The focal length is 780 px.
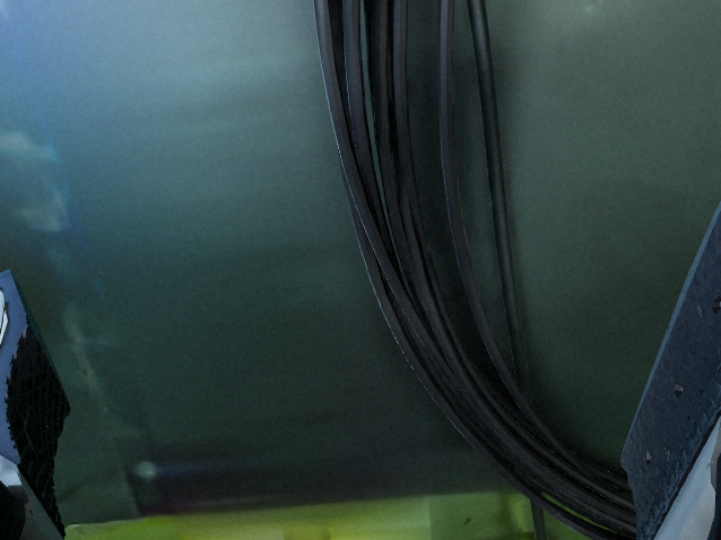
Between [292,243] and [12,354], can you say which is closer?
[12,354]

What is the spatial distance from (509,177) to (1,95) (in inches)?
5.14

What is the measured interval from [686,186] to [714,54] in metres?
0.036

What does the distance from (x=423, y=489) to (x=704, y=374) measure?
0.595 ft

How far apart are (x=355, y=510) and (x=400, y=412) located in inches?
1.89

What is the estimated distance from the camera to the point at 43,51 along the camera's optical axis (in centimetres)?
18.9

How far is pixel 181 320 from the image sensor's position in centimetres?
23.2

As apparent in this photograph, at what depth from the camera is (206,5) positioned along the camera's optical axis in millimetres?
183

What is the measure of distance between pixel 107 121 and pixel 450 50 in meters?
0.089

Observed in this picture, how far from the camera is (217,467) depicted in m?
0.265

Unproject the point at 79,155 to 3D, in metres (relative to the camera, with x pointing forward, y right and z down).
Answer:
(0.204, -0.073, -0.030)

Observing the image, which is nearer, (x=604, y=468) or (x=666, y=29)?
(x=666, y=29)

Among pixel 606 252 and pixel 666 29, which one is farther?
pixel 606 252

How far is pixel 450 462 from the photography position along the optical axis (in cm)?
26.4

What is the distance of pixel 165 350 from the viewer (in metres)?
0.238

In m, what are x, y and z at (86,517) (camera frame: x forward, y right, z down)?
(0.279, -0.097, 0.088)

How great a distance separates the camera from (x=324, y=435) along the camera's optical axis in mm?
257

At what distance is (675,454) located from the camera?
0.111 m

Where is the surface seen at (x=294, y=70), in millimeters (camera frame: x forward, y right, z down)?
(192, -16, -49)

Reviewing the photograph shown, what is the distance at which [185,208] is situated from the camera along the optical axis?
0.212 metres

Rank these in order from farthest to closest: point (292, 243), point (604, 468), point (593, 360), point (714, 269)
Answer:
point (604, 468) → point (593, 360) → point (292, 243) → point (714, 269)

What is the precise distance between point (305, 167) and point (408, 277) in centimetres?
4.0

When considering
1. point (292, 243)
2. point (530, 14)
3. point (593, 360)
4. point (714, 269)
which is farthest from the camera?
point (593, 360)
